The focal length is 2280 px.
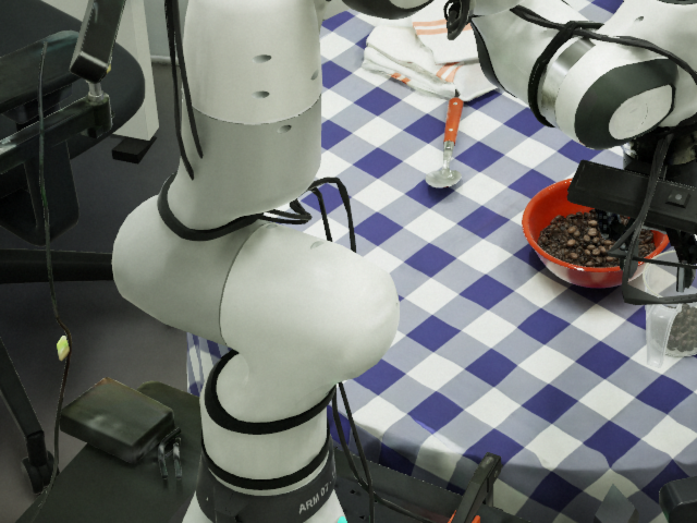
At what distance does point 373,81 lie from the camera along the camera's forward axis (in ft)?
9.097

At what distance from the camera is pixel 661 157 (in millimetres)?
2078

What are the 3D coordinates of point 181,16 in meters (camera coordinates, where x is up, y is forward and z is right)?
(0.433, 4.036, -0.296)

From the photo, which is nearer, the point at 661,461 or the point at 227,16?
the point at 227,16

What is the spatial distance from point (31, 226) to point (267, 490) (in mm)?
1224

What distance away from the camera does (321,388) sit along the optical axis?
1884mm

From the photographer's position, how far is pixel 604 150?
264.7 centimetres

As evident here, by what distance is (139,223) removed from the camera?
6.179 feet

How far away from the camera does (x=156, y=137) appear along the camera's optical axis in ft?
12.929

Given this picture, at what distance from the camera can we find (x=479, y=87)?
107.54 inches

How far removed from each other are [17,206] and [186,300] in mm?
1333

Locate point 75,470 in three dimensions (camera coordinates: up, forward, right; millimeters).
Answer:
(-208, 2272, -272)

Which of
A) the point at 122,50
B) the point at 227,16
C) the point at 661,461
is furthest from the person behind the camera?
the point at 122,50

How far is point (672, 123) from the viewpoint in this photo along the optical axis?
2.089 metres

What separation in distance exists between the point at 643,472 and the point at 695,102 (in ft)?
1.297

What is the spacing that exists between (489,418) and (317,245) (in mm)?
519

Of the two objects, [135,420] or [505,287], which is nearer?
[135,420]
